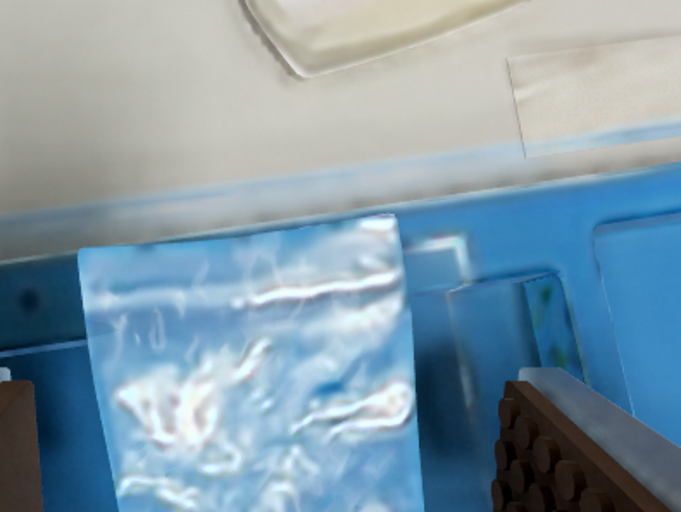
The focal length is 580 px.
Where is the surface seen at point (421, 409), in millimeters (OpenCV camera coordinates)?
(10, 21, 84)

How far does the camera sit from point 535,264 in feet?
0.26

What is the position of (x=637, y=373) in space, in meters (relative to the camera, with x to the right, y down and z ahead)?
(0.041, 0.017, 0.091)

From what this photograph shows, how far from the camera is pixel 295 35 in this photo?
3.38 inches

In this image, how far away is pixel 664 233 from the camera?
0.09 meters

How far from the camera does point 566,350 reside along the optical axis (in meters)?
0.08

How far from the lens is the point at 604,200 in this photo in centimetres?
8.2

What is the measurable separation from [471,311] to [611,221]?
2.1 cm

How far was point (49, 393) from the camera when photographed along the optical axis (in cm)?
7.5

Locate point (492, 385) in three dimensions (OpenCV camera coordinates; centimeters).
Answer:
(2.0, 1.8, 8.7)

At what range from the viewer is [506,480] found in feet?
0.22

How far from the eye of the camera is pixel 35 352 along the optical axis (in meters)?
0.08

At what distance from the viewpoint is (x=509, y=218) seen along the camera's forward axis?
0.262 feet
